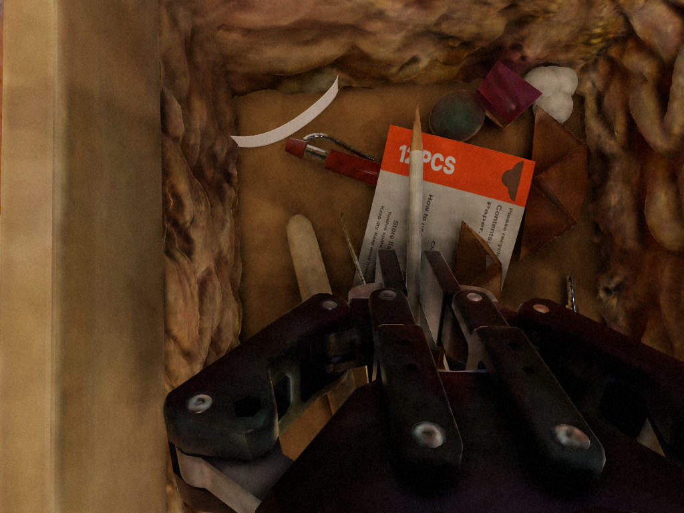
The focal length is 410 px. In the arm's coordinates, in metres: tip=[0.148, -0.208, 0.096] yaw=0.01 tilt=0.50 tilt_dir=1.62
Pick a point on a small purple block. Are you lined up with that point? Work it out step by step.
Small purple block: at (503, 91)
Spot straight below the gripper: (404, 272)
Gap right in the picture ≈ 0.038 m
Gap up in the picture ≈ 0.074 m
Picture right, in the arm's axes = (cos(yaw), sin(yaw)) = (cos(0.01), sin(0.01)) = (1.000, 0.010)
Picture up, in the arm's axes = (-sin(yaw), cos(yaw)) = (-0.010, 1.000)
Move = gap right * picture right + gap up * picture up = 0.038 * (1.000, 0.010) + 0.074 * (-0.010, 1.000) = (0.037, 0.074) m
New position = tip + move = (0.148, -0.208) + (0.037, 0.074) = (0.185, -0.134) m
Length of the move = sqrt(0.037^2 + 0.074^2) = 0.083 m
Lined up (within 0.02 m)? 0.083 >= 0.02, so no
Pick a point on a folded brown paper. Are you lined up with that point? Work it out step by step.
Folded brown paper: at (556, 205)
Spot straight below the gripper: (404, 272)
Gap right in the picture ≈ 0.064 m
Gap up in the picture ≈ 0.030 m
Picture right, in the arm's axes = (cos(yaw), sin(yaw)) = (cos(0.01), sin(0.01)) = (1.000, 0.010)
Picture up, in the arm's axes = (-sin(yaw), cos(yaw)) = (-0.010, 1.000)
Move = gap right * picture right + gap up * picture up = 0.064 * (1.000, 0.010) + 0.030 * (-0.010, 1.000) = (0.064, 0.031) m
New position = tip + move = (0.148, -0.208) + (0.064, 0.031) = (0.212, -0.177) m
Length of the move = sqrt(0.064^2 + 0.031^2) = 0.071 m
Lined up (within 0.02 m)? 0.071 >= 0.02, so no
